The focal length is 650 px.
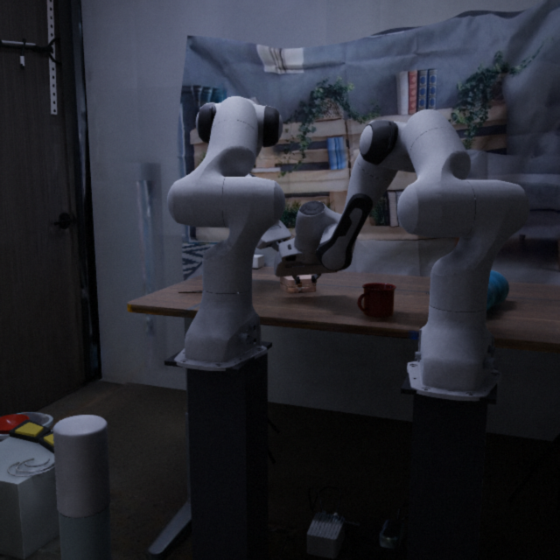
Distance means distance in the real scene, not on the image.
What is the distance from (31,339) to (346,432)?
1.66 m

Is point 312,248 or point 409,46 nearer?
point 312,248

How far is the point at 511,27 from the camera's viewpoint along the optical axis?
207.7 cm

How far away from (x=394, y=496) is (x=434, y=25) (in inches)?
68.13

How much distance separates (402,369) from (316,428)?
20.15 inches

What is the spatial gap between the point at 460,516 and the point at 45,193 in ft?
8.92

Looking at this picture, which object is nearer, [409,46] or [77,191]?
[409,46]

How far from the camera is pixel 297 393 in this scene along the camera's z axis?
340.1cm

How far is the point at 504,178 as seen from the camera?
2.18m

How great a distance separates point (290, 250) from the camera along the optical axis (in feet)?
6.22

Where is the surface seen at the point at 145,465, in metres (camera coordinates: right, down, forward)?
(-0.573, 0.793, 2.762)

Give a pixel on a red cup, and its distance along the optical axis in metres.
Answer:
(380,294), 1.746 metres

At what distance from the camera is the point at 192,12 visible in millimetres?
3215

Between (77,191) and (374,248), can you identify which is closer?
(374,248)

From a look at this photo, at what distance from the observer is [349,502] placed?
2.47 meters

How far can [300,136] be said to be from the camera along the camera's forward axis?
2.40 m

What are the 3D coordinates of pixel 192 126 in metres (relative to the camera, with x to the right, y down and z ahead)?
(-0.348, -0.607, 2.563)

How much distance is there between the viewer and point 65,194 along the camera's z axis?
3.47 metres
